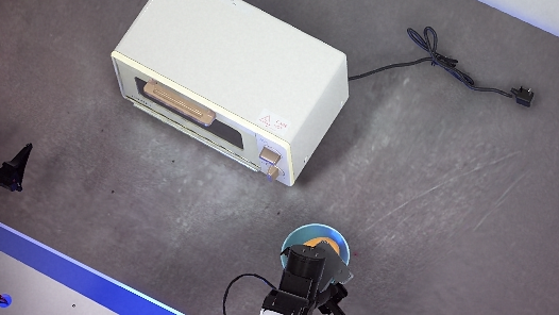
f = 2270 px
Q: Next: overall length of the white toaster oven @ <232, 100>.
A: Approximately 0.39m
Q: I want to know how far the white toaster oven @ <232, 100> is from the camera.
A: Approximately 3.90m
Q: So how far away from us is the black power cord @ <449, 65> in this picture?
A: Approximately 4.13m
